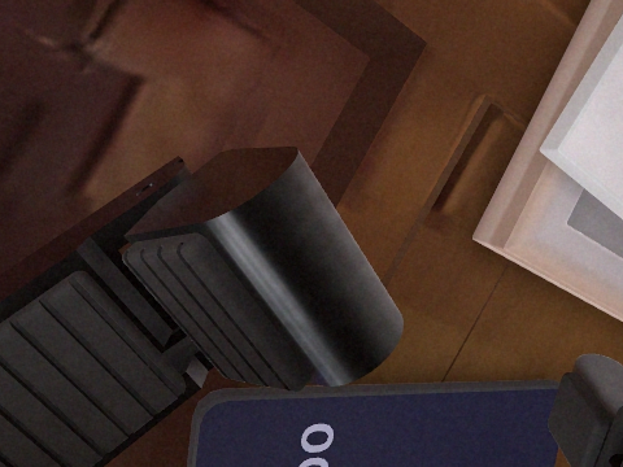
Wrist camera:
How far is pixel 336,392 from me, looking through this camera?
188 millimeters
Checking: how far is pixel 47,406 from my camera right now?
66 millimeters
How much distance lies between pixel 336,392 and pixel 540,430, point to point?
95 millimeters
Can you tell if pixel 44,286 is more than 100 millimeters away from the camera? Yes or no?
no
